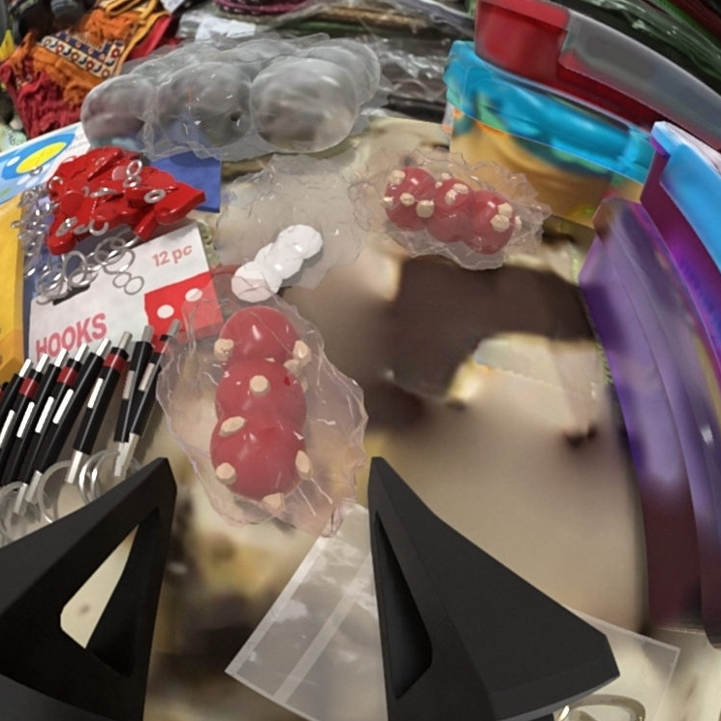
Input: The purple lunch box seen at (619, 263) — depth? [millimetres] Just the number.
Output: 134
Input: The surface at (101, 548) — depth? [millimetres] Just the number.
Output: 58
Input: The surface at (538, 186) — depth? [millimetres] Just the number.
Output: 193
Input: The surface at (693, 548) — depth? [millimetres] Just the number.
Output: 85
